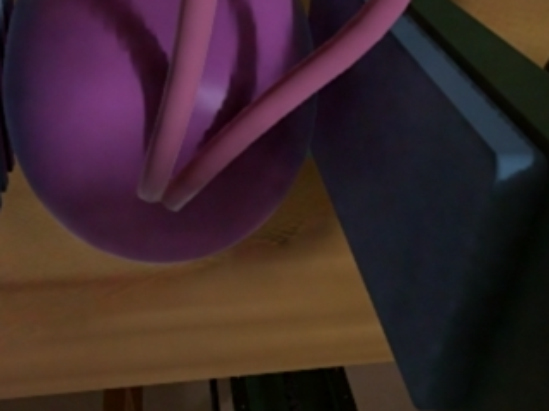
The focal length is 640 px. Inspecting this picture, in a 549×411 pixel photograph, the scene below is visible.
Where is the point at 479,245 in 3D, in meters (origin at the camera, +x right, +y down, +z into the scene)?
(0.012, 0.002, 0.042)

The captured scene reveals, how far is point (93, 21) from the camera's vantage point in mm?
53

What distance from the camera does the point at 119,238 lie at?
5.9cm

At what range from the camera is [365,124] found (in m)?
0.060

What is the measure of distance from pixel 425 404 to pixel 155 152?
0.028 meters

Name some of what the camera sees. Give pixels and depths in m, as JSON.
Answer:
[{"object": "purple bottle cap", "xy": [166, 133], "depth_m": 0.050}]

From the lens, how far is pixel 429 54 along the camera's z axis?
5.0 centimetres

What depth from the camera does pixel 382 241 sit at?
57mm

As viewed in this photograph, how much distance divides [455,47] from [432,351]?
0.022 meters

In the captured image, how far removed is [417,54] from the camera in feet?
0.164

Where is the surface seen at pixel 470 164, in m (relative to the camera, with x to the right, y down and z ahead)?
(0.012, -0.003, 0.041)

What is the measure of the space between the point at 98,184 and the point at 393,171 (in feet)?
0.082

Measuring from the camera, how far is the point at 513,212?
0.041m

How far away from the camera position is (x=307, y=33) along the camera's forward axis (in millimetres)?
67
